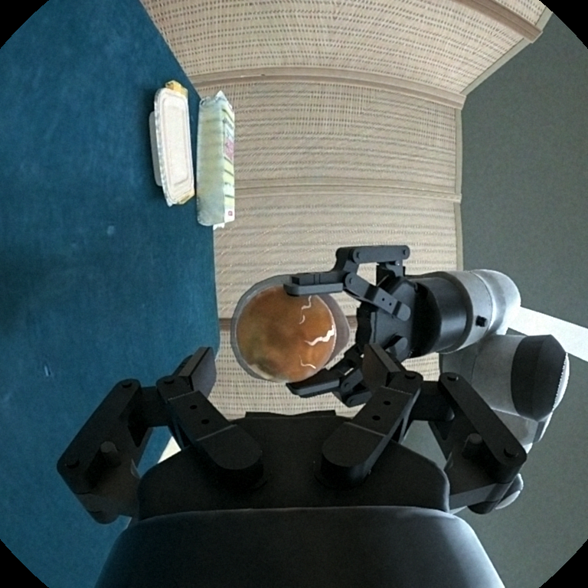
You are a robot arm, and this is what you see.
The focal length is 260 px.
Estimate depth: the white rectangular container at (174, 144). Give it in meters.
0.349

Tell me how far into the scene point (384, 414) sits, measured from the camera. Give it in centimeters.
7.0

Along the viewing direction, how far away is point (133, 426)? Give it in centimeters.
8.9

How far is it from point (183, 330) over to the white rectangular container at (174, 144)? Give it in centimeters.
34.4

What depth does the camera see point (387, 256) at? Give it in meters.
0.193

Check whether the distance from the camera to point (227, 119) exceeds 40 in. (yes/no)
No

